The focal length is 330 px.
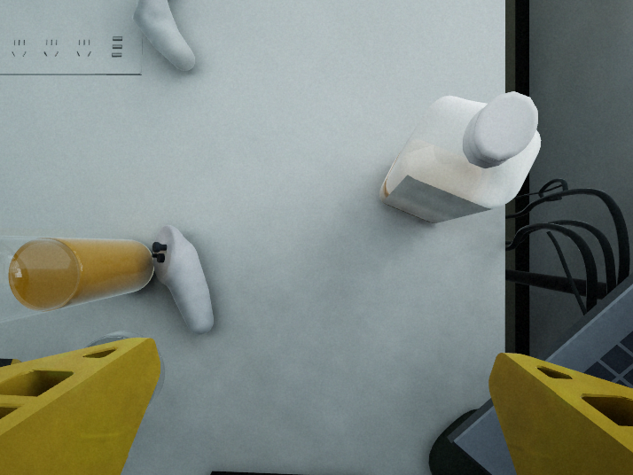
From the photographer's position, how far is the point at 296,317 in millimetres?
404

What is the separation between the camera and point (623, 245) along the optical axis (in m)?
0.261

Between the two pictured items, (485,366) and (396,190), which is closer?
(396,190)

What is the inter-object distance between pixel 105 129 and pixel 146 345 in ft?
1.409

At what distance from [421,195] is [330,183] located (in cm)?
14.8

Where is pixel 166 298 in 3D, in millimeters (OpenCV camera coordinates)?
(-185, 75, 412)

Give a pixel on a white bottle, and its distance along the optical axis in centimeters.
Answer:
[444, 150], 21.4 centimeters

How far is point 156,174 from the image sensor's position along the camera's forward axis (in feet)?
1.364

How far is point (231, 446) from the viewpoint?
0.404 m

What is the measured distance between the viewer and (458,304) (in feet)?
1.298

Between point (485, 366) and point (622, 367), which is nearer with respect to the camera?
point (622, 367)

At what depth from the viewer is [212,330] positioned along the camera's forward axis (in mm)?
408

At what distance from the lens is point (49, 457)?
0.061m

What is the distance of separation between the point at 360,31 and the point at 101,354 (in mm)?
446

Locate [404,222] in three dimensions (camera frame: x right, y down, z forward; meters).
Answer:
(0.108, -0.018, 0.401)

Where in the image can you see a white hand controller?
(193, 296)

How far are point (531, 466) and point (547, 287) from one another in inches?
27.70

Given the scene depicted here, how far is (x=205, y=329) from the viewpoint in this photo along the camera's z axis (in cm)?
38.3
